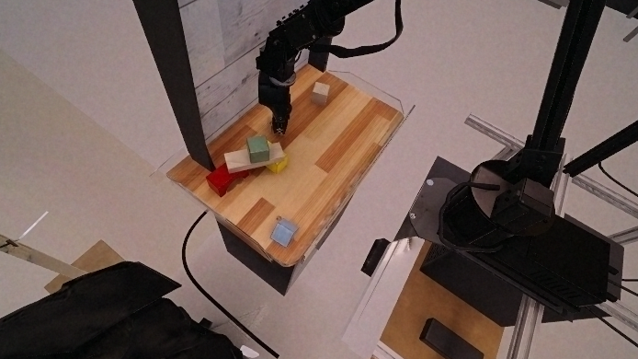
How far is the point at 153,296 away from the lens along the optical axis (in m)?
0.350

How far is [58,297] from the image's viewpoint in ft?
1.110

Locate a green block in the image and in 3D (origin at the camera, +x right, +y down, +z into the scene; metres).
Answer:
(254,144), at (-0.097, -0.053, 0.422)

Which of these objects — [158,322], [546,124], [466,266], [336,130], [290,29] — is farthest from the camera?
[466,266]

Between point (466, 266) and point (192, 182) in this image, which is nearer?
point (192, 182)

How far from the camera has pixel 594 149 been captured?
0.530 metres

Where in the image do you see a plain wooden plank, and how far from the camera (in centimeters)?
[277, 153], 45.6 centimeters

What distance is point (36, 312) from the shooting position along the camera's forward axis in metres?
0.325

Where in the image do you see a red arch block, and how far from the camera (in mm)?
(214, 179), 430 mm

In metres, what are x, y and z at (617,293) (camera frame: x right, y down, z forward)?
(0.546, 0.208, 0.548)

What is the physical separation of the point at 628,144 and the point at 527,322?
13.28 inches

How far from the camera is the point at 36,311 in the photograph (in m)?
0.326

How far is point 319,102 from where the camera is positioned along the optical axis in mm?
579

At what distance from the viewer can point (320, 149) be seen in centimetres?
52.7

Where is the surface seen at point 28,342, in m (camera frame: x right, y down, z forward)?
(-0.332, 0.186, 0.312)

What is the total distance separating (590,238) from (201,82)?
1.840 ft

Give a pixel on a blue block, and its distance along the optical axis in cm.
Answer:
(289, 231), 41.8 cm

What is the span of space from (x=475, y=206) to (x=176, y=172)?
438 millimetres

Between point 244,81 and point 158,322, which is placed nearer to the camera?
point 158,322

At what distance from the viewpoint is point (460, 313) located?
78.2 cm

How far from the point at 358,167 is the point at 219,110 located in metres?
0.257
